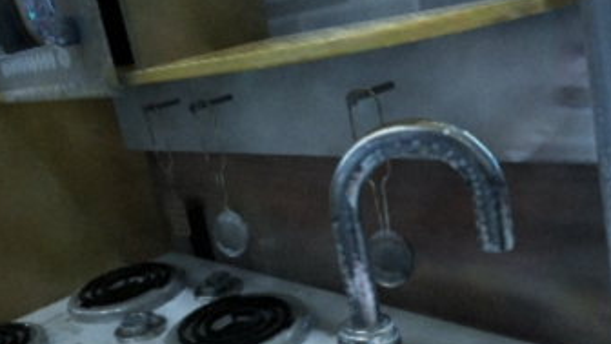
Distance of the faucet @ <437, 142> from the lens? Use centimeters.
35.3 centimetres

From the camera's point of view, is the hanging utensil @ <384, 242> more than 80 centimetres away?
no

Please tell me whether point <506, 86> or point <386, 30> is farther from the camera.
point <506, 86>

So how far is the hanging utensil @ <384, 242> from the faucet @ <437, 142>? Use centimeters.
15.2 centimetres

